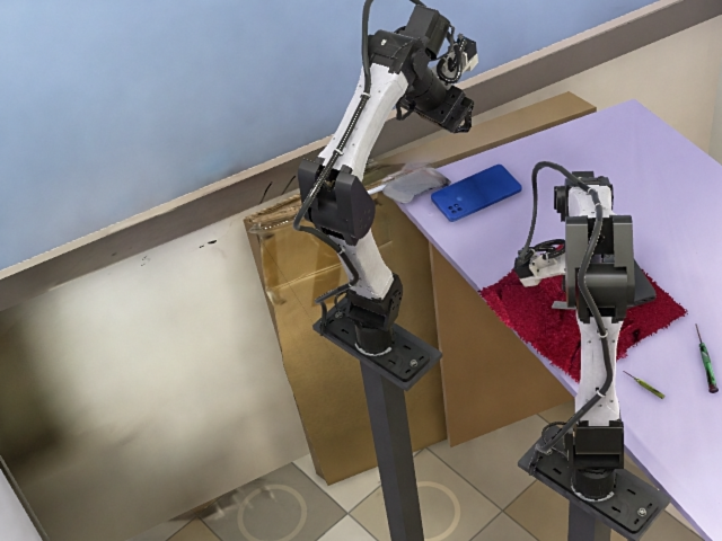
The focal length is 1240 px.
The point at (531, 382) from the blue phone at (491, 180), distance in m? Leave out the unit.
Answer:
0.8
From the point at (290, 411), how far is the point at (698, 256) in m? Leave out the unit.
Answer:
1.1
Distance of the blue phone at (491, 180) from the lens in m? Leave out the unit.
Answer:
2.4
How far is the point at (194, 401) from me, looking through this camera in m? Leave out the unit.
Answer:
2.8
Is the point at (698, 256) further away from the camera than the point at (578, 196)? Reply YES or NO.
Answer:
YES.
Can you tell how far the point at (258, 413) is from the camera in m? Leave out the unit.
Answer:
2.9
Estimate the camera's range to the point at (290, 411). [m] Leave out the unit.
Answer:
2.9
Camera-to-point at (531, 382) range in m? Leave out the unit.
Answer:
3.0
